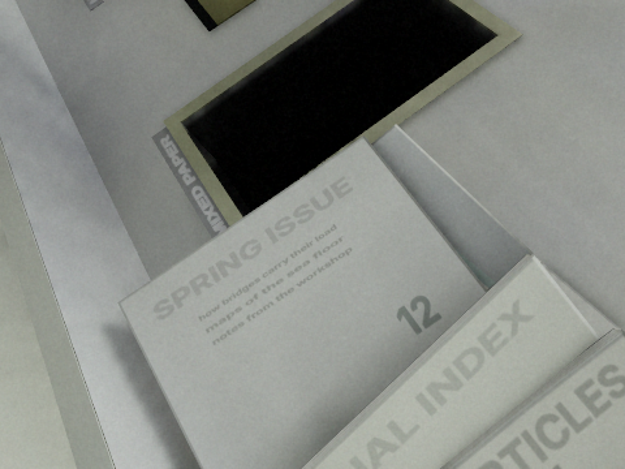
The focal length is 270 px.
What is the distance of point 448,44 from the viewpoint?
348mm

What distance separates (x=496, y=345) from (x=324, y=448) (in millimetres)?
92

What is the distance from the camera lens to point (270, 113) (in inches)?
15.72

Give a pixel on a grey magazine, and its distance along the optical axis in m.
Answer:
(443, 390), 0.125 m

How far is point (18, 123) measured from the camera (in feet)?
0.843

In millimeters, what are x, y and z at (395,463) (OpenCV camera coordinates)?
(37, 103, 123)

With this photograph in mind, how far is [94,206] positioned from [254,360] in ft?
0.781

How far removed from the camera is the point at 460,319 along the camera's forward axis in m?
0.129

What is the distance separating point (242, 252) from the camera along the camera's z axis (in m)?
0.186

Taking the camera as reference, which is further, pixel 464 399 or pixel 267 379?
pixel 267 379

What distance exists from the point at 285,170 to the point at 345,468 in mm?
679

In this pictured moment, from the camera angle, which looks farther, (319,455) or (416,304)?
(416,304)

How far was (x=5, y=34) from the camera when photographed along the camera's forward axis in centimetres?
34.6

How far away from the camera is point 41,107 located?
30.9 centimetres

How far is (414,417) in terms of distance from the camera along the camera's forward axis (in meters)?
0.124

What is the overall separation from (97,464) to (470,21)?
49.1cm

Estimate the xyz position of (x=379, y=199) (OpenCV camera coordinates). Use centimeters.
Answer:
(4.5, -2.3, 18.4)

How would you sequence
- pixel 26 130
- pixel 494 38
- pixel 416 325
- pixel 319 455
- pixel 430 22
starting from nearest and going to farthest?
pixel 319 455, pixel 416 325, pixel 26 130, pixel 494 38, pixel 430 22
